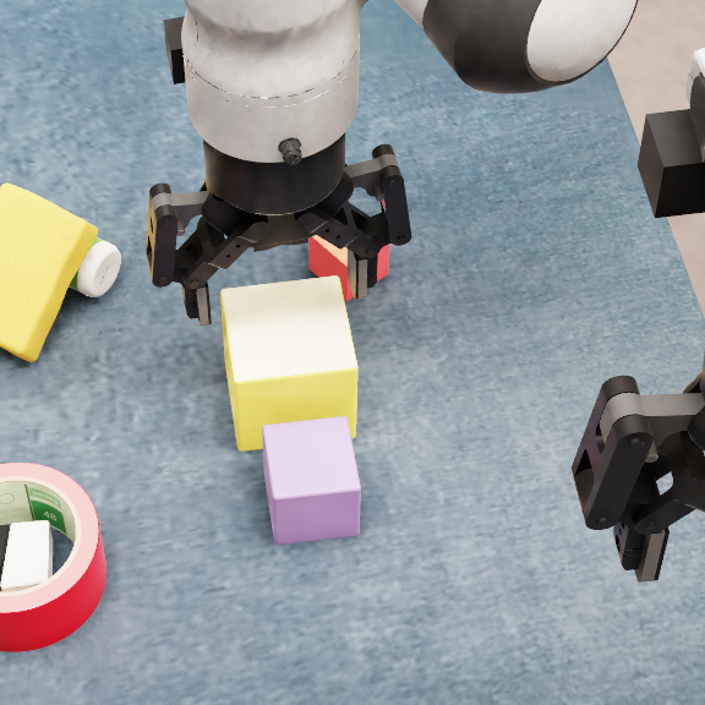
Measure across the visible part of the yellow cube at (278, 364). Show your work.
Physical size ≈ 7.7 cm
Edge pixels: (226, 371), (355, 355)
Size in the image = √((355 − 226)² + (371 − 355)²) = 130 px
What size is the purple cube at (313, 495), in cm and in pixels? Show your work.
Physical size ≈ 7.1 cm
Edge pixels: (305, 421), (319, 540)
Size in the image = √((319 − 305)² + (540 − 421)²) = 120 px
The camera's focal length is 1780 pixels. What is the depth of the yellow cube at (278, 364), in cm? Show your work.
Distance = focal length × physical size / size in the image = 1780 × 7.7 / 130 = 105.4 cm
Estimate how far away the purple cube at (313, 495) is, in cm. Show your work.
Distance = focal length × physical size / size in the image = 1780 × 7.1 / 120 = 105.3 cm
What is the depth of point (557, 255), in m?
1.161
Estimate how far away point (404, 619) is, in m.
1.008
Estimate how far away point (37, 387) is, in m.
1.137
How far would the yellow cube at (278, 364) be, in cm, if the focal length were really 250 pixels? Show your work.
Distance = focal length × physical size / size in the image = 250 × 7.7 / 130 = 14.8 cm
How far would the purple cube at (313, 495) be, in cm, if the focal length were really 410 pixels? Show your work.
Distance = focal length × physical size / size in the image = 410 × 7.1 / 120 = 24.3 cm
